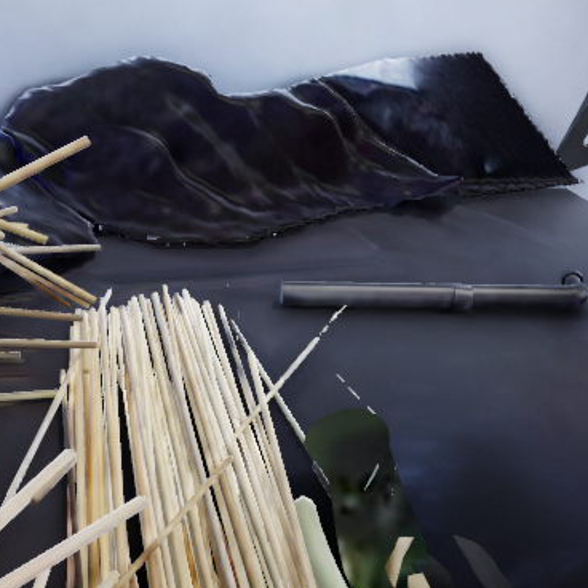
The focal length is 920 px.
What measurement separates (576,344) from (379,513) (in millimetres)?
204

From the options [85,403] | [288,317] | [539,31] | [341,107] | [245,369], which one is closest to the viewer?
[85,403]

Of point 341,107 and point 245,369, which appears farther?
point 341,107

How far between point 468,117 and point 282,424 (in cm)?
37.8

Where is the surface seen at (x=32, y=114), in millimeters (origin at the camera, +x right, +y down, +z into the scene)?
(-167, -115, 591)

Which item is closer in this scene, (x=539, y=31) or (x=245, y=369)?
(x=245, y=369)

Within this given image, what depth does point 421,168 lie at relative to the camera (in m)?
0.640

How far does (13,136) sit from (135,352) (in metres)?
0.228

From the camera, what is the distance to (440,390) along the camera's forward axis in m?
0.403

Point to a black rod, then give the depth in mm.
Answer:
[510, 296], 483 mm

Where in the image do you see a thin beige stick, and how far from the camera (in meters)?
(230, 507), 0.300 meters

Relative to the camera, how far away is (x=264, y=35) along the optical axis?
62.6cm

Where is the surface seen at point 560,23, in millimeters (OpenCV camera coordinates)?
(195, -199, 673)

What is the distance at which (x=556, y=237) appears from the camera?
60.8cm

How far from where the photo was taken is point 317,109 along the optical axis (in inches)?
24.15

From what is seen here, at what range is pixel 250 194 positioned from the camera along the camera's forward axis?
24.10 inches

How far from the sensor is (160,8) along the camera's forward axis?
1.979ft

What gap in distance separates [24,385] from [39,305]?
83 millimetres

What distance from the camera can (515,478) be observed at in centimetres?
34.2
